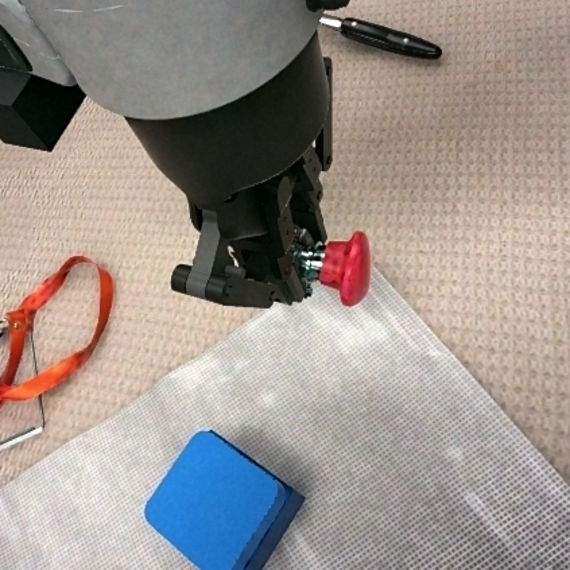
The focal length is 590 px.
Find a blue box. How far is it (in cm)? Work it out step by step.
Position in the image: (210, 487)
Endpoints: (167, 473), (274, 548)
Size in pixels = sqrt((274 - 167)^2 + (548 - 473)^2) = 131 px
True size ≈ 7.8 cm
Distance = focal length * true size / size in pixels = 590 * 7.8 / 131 = 35.1 cm
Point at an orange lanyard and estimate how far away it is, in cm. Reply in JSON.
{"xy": [12, 392], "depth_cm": 44.7}
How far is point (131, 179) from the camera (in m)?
0.54
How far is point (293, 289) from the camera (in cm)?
31.3
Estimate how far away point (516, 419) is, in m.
0.35
